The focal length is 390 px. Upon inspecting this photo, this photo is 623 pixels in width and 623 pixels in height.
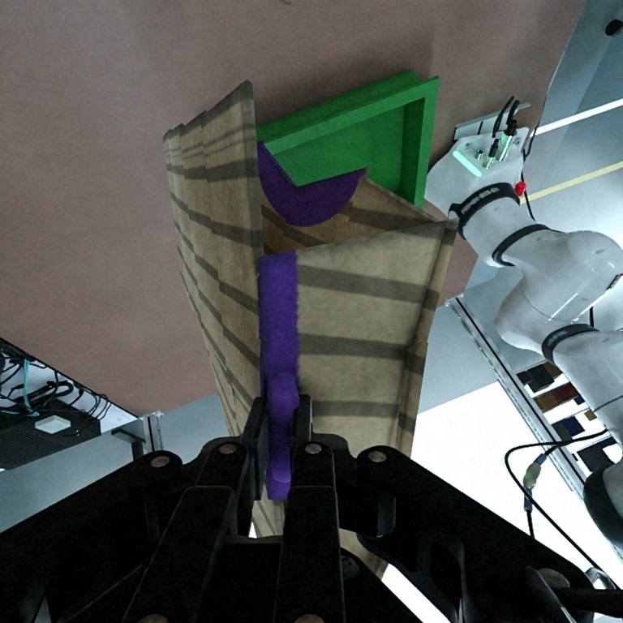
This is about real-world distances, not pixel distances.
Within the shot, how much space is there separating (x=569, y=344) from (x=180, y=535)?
27.39 inches

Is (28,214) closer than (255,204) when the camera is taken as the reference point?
No

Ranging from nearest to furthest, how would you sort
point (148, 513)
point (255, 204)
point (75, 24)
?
point (148, 513) → point (255, 204) → point (75, 24)

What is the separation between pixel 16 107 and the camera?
0.496 meters

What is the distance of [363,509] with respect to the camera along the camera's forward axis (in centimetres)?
10.9

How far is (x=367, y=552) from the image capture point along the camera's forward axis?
0.631 feet

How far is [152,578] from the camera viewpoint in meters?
0.071

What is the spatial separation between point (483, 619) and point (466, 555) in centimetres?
1.2

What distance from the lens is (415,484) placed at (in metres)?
0.099

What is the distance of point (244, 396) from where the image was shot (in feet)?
0.665

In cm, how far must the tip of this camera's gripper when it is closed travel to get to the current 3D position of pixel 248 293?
5.5

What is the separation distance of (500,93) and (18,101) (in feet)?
2.574

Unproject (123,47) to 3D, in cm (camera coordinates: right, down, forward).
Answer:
(-23.1, -32.5, 48.5)

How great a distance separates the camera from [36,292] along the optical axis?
741 millimetres

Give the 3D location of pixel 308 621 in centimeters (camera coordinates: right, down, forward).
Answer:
(0.0, 4.9, 6.3)

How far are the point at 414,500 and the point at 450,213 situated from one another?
787mm

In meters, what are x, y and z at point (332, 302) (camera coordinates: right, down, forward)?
(0.008, -0.003, 0.155)

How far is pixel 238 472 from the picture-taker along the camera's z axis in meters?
0.108

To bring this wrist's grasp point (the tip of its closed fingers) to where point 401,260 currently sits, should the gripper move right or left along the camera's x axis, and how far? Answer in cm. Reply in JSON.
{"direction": "right", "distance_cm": 4.6}

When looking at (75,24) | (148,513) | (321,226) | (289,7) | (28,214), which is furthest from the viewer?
(28,214)

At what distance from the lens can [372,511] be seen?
0.353 ft

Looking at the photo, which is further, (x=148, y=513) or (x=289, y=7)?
(x=289, y=7)

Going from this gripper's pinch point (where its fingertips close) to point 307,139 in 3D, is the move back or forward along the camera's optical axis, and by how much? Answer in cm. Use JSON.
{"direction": "forward", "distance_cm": 43.7}

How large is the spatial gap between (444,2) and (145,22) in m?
0.421

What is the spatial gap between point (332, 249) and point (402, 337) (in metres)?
0.048

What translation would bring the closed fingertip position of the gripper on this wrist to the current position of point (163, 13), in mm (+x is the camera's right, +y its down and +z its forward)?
(-166, -401, 308)

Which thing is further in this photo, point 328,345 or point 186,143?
point 186,143
